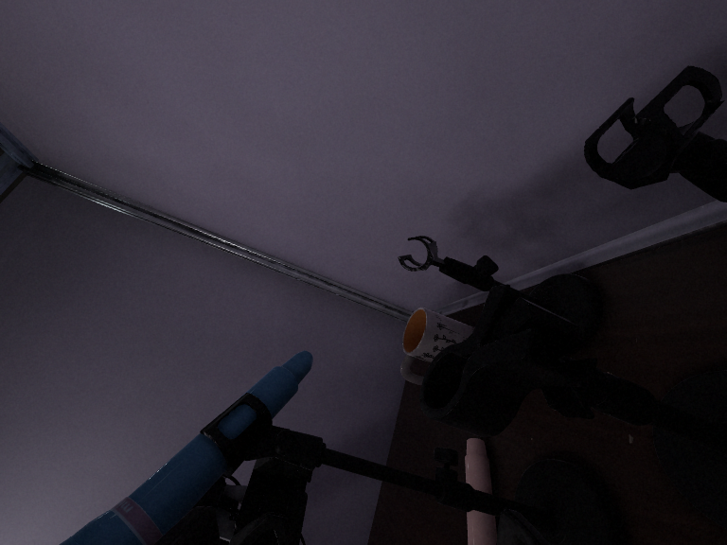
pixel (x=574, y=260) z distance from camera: 0.444 metres.
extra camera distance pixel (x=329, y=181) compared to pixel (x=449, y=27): 0.217 metres.
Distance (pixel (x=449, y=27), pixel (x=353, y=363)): 0.721 metres.
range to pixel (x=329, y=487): 0.710 metres.
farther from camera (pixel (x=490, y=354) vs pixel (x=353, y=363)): Pixel (x=353, y=363).
